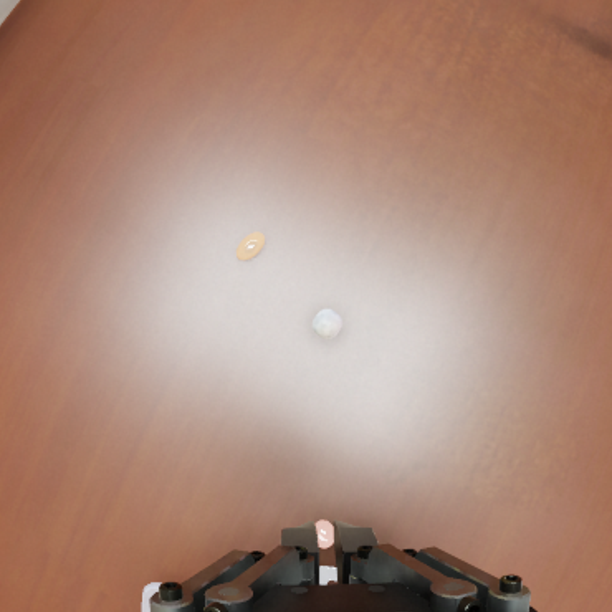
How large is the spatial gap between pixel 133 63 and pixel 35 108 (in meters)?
0.071

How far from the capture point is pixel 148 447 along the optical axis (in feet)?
0.904

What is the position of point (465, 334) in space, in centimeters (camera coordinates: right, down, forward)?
(8.7, 1.5, 28.5)

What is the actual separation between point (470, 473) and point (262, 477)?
113mm

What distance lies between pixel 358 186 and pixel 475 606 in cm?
23.8

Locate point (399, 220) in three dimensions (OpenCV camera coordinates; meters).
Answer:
(0.052, -0.048, 0.295)

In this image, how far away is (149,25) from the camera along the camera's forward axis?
1.052 ft

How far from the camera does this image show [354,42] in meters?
0.316

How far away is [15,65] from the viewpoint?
0.318 meters

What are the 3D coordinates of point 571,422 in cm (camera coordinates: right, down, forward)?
(15.1, 6.4, 27.6)

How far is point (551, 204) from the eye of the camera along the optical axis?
29.8 cm

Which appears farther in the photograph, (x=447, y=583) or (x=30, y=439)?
(x=30, y=439)

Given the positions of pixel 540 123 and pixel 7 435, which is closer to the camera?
pixel 7 435

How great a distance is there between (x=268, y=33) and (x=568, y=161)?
0.668 ft

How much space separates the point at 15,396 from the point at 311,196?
206mm

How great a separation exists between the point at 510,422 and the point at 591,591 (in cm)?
12.1

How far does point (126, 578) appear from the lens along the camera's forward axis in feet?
0.862

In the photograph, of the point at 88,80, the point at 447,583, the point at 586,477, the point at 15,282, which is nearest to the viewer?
the point at 447,583

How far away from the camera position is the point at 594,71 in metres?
0.315

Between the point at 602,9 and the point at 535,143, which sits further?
the point at 602,9

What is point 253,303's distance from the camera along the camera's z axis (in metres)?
0.288

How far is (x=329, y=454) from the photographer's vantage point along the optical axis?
10.80 inches

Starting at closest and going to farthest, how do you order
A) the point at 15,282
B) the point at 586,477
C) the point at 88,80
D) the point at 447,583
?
1. the point at 447,583
2. the point at 586,477
3. the point at 15,282
4. the point at 88,80
